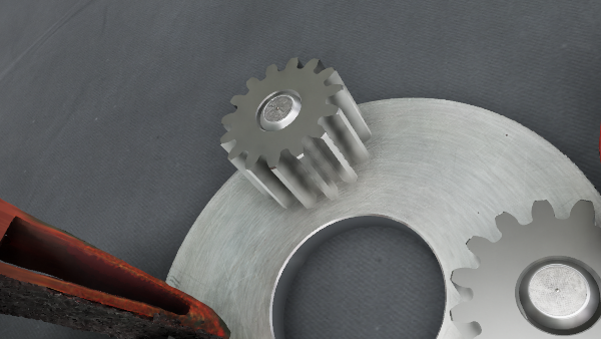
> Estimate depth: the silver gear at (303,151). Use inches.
6.1 inches
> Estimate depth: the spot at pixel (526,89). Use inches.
6.8 inches
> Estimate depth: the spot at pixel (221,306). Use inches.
6.7 inches
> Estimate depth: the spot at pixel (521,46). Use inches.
7.2 inches
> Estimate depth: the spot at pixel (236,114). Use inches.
6.9 inches
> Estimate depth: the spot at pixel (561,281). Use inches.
4.2 inches
